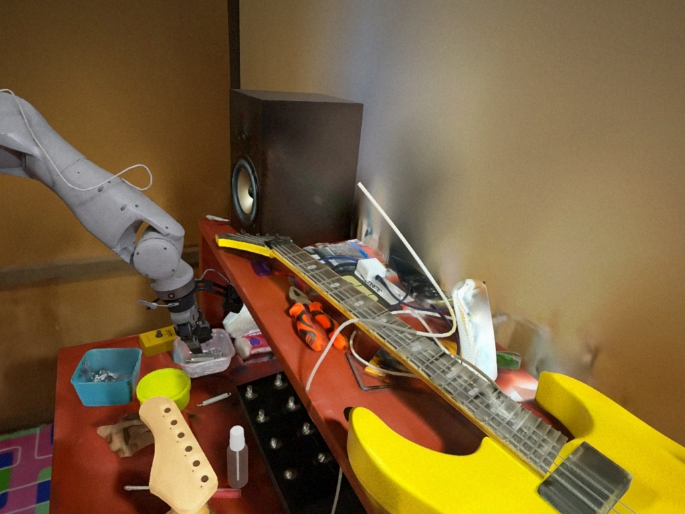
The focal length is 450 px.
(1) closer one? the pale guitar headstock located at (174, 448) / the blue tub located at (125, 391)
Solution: the pale guitar headstock
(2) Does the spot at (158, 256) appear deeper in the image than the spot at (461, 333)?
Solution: yep
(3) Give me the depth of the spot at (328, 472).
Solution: around 70.7 cm
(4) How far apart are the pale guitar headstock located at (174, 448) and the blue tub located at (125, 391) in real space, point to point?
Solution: around 29.4 cm
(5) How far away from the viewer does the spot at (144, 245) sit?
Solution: around 76.4 cm
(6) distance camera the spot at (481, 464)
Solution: around 38.6 cm
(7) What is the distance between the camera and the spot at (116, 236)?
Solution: around 78.3 cm
